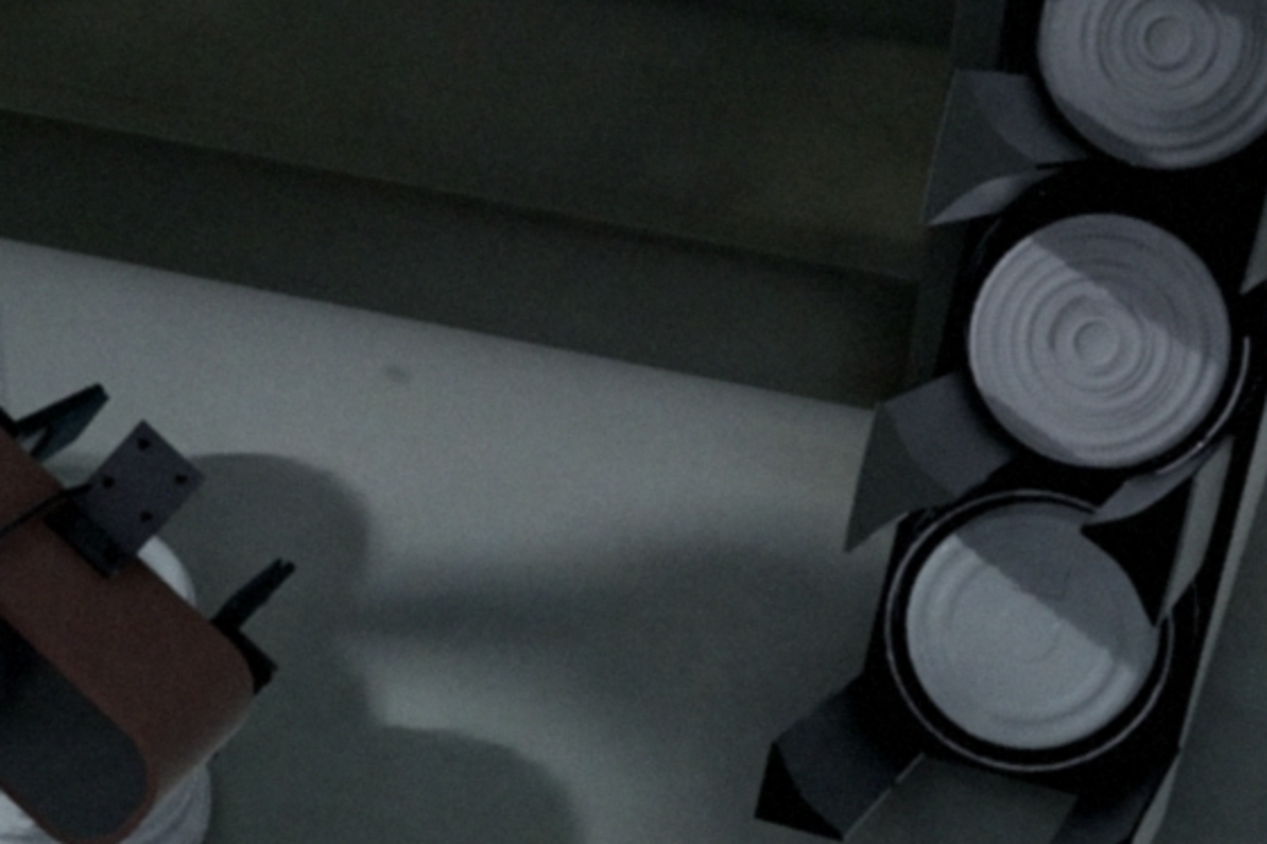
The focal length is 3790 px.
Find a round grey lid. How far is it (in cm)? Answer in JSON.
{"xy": [1046, 607], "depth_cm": 135.8}
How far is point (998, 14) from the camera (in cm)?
136.1
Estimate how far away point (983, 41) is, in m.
1.371
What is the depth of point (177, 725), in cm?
113.1
